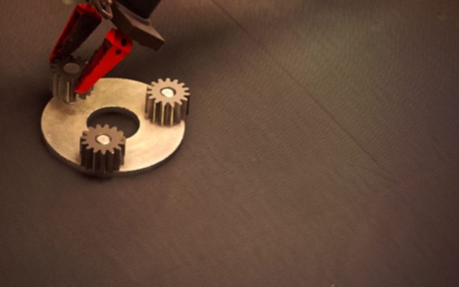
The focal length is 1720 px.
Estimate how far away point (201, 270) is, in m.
1.516
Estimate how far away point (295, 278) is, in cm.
151.7
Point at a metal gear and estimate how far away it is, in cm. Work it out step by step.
Pixel: (154, 106)
Edge pixels: (145, 101), (189, 101)
Size in pixels = 189 - 145 = 44 px
Physical size ≈ 4.2 cm
Depth = focal length * physical size / size in pixels = 1720 * 4.2 / 44 = 164.2 cm
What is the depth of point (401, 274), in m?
1.532
